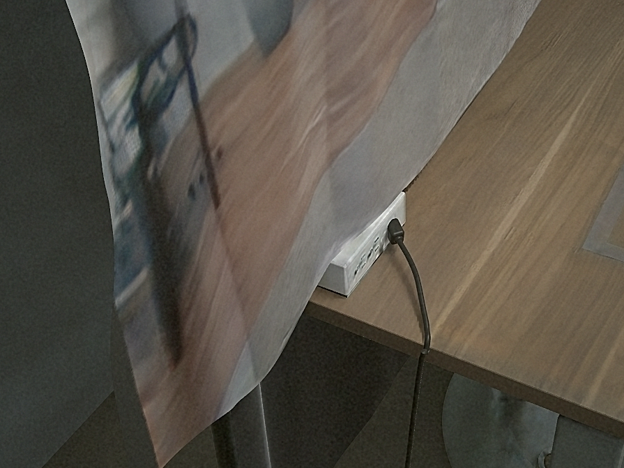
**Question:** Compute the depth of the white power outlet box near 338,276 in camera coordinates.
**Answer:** 106.8 centimeters

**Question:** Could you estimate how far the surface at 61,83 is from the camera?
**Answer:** 172.9 centimeters

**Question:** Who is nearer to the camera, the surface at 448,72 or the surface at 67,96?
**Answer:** the surface at 448,72

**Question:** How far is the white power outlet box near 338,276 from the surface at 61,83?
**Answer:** 86.0 centimeters

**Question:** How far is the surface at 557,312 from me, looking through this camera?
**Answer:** 105.6 centimeters

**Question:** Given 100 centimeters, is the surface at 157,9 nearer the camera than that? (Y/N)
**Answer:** Y

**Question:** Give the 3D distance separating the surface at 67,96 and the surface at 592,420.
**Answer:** 112.9 centimeters

